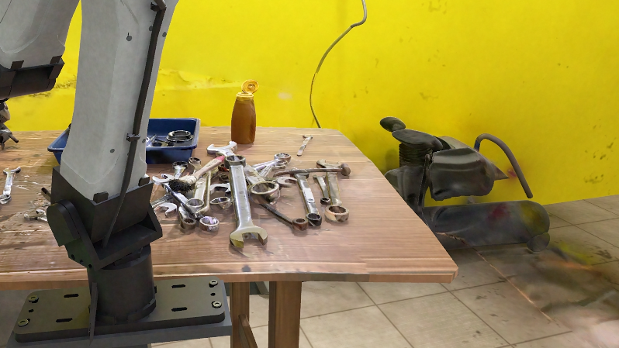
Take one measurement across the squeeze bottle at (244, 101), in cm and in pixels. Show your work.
Real span ≈ 14.7 cm
Opposite edges: (242, 144), (246, 79)
Apparent span = √((246 − 242)² + (144 − 79)²) = 65 px
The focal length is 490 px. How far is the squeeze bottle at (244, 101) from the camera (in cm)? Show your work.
Depth = focal length × real span / apparent span = 490 × 14.7 / 65 = 110.8 cm
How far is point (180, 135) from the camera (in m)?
1.072
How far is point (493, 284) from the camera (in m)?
1.843
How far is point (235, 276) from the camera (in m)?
0.600
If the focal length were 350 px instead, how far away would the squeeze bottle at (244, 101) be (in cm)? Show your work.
Depth = focal length × real span / apparent span = 350 × 14.7 / 65 = 79.2 cm
